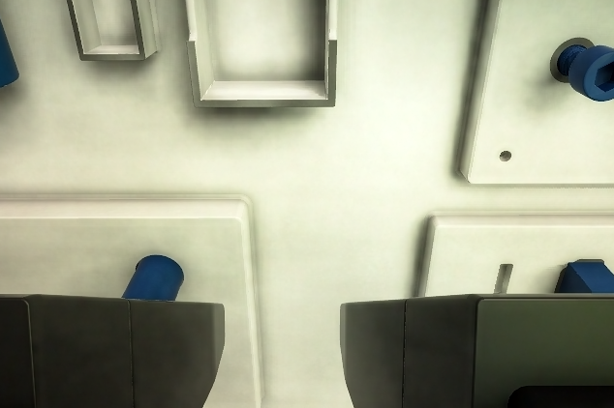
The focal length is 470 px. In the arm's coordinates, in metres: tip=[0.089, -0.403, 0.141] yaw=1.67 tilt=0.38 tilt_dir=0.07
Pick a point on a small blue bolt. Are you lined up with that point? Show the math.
Small blue bolt: at (590, 78)
Going straight down, the gripper lands at: (289, 209)
Offset right in the image ≈ 0.077 m
Offset up in the image ≈ 0.054 m
Image right, in the arm's axes = (cos(yaw), sin(yaw)) = (cos(1.67), sin(1.67)) = (-0.099, 0.995)
Image up, in the arm's axes = (-sin(yaw), cos(yaw)) = (-0.995, -0.099)
Move = offset right · image right + offset up · image up = 0.077 · (-0.099, 0.995) + 0.054 · (-0.995, -0.099) = (-0.061, 0.071) m
Goal = tip + move = (0.089, -0.403) + (-0.061, 0.071) = (0.028, -0.332) m
Length of the move = √((-0.061)² + 0.071²) = 0.094 m
Lined up (within 0.02 m)? 0.094 ≥ 0.02, so no
